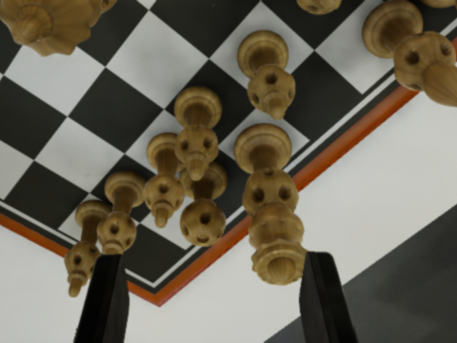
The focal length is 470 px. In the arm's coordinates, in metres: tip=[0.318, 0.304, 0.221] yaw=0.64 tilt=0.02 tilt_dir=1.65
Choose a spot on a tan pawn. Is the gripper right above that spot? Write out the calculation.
Tan pawn: pixel (268, 72)
Where the gripper would land: (208, 59)
Offset right in the image ≈ 0.026 m
Offset up in the image ≈ 0.012 m (measured parallel to the ground, though from here the point appears below the landing spot)
Image right, in the arm's axes = (cos(yaw), sin(yaw)) = (cos(0.64), sin(0.64)) = (0.802, 0.597)
Image up, in the arm's axes = (-sin(yaw), cos(yaw)) = (-0.597, 0.802)
Move = offset right × image right + offset up × image up = 0.026 × (0.802, 0.597) + 0.012 × (-0.597, 0.802) = (0.014, 0.025) m
Goal = tip + move = (0.318, 0.304) + (0.014, 0.025) = (0.332, 0.329) m
Distance to move = √(0.014² + 0.025²) = 0.029 m
Lined up (within 0.02 m)? 0.029 ≥ 0.02, so no
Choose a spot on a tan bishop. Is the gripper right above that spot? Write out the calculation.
Tan bishop: pixel (415, 68)
Where the gripper would land: (208, 59)
Offset right in the image ≈ 0.086 m
Offset up in the image ≈ 0.018 m
Image right, in the arm's axes = (cos(yaw), sin(yaw)) = (cos(0.64), sin(0.64)) = (0.802, 0.597)
Image up, in the arm's axes = (-sin(yaw), cos(yaw)) = (-0.597, 0.802)
Move = offset right × image right + offset up × image up = 0.086 × (0.802, 0.597) + 0.018 × (-0.597, 0.802) = (0.058, 0.066) m
Goal = tip + move = (0.318, 0.304) + (0.058, 0.066) = (0.376, 0.370) m
Distance to move = √(0.058² + 0.066²) = 0.088 m
Lined up (within 0.02 m)? 0.088 ≥ 0.02, so no
